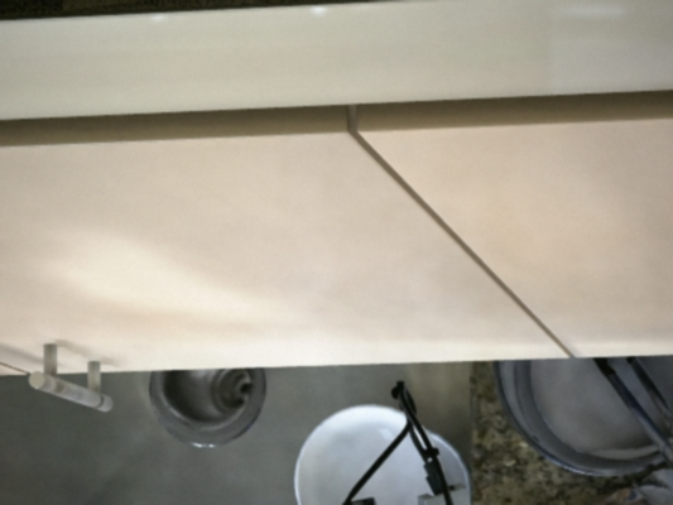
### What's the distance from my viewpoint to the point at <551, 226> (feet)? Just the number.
5.0

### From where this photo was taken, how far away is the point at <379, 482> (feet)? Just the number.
8.9

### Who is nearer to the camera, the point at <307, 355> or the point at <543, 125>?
point at <543, 125>

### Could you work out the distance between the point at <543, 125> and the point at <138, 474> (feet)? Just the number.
5.8

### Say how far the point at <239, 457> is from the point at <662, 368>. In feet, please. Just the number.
1.5

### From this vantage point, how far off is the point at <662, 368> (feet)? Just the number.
8.8

